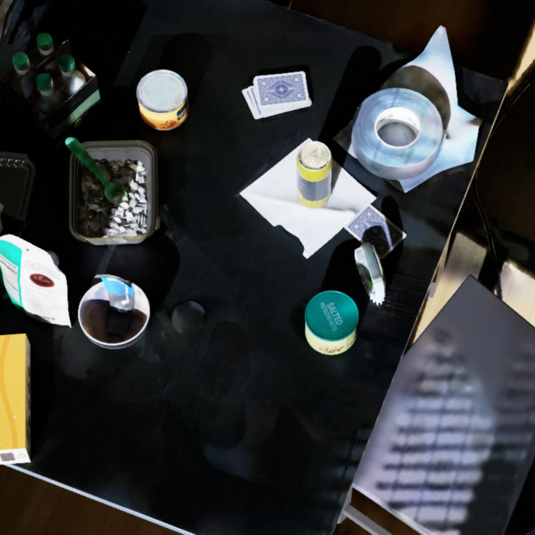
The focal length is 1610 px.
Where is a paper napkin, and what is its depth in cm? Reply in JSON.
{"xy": [275, 198], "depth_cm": 271.9}
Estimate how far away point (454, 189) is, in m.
2.737
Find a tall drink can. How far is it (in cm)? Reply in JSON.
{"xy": [311, 158], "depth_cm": 259.4}
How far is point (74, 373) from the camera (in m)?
2.589
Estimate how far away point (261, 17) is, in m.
2.871
